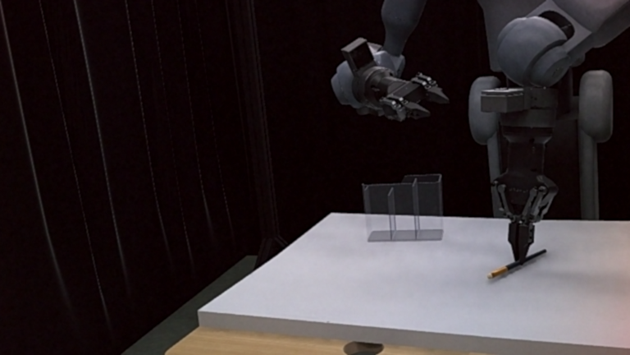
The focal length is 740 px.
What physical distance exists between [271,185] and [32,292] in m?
0.813

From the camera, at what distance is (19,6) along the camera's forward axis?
7.149 feet

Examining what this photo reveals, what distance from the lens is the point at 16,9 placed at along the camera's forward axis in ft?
7.145

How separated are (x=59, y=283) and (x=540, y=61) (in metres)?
1.748

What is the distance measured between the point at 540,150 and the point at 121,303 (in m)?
1.895

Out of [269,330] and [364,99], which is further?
[364,99]

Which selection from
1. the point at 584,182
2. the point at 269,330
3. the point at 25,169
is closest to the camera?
the point at 269,330

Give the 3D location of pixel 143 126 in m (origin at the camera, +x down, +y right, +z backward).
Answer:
(-0.191, -0.639, -2.754)

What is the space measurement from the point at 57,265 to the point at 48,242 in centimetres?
9.4

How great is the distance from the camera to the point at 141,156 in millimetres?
2747

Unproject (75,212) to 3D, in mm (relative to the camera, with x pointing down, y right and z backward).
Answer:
(111, -760, -2357)

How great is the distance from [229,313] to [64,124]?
150.5 cm

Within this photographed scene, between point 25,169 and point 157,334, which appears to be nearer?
point 25,169

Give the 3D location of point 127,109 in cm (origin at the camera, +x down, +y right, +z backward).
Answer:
(-24.6, -68.0, -269.0)

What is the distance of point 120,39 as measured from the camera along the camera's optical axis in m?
2.651

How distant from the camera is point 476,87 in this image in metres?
1.527

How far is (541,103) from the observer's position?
3.325ft

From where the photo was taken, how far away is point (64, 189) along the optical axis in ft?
7.639

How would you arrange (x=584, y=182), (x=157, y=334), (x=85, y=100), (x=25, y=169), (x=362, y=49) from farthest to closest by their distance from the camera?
(x=157, y=334), (x=85, y=100), (x=25, y=169), (x=584, y=182), (x=362, y=49)

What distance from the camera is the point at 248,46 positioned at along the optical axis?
2369mm

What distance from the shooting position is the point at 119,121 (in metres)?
2.668

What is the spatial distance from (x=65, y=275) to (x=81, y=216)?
19.3 centimetres

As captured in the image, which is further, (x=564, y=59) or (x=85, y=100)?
(x=85, y=100)
